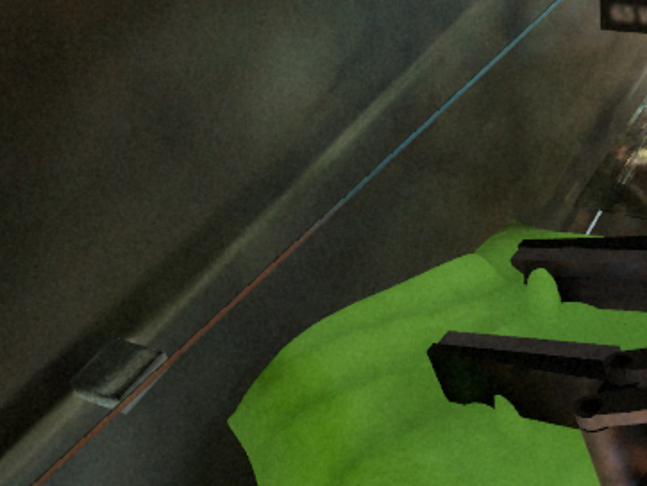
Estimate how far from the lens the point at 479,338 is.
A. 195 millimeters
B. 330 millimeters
B
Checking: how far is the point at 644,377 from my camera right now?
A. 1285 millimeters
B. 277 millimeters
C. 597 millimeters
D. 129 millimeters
B
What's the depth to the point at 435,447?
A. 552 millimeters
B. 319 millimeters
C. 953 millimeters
B
